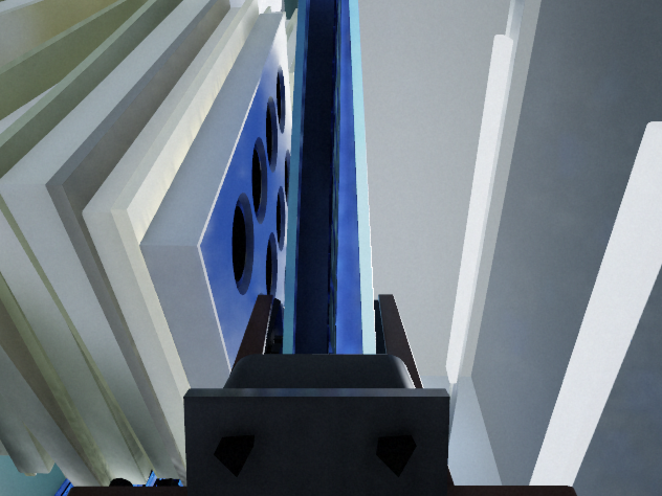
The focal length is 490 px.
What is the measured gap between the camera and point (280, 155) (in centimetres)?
36.0

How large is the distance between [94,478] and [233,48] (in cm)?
27.6

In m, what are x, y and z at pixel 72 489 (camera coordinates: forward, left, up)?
(0.079, 0.042, -0.040)

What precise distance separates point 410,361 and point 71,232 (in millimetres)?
131

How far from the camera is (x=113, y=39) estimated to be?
0.848 feet

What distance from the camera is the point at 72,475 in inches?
11.60

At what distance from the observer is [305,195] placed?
138 millimetres

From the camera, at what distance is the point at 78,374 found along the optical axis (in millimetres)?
246

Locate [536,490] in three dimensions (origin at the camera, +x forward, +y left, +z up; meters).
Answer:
(0.079, -0.034, -0.040)

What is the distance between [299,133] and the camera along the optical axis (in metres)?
0.14

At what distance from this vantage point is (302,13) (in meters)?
0.15

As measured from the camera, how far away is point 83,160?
17.3 centimetres

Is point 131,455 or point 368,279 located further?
point 131,455

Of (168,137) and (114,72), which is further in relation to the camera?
(114,72)

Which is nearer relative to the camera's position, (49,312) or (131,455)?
(49,312)

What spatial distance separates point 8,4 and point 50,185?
0.18 meters

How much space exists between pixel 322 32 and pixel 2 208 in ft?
0.43
